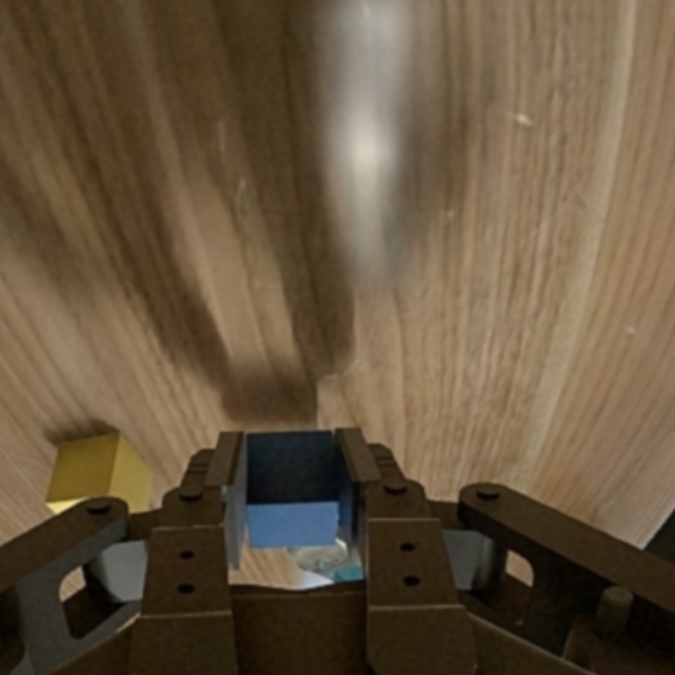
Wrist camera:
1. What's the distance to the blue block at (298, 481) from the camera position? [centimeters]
Approximately 15 cm
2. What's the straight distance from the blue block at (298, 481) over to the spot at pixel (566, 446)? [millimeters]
Approximately 122 mm
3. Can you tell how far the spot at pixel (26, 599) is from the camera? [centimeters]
Approximately 8 cm
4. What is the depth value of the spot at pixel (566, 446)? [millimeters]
Approximately 218 mm
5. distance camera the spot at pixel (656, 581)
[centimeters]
Approximately 8 cm
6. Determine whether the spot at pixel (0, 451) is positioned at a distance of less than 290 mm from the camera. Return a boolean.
True
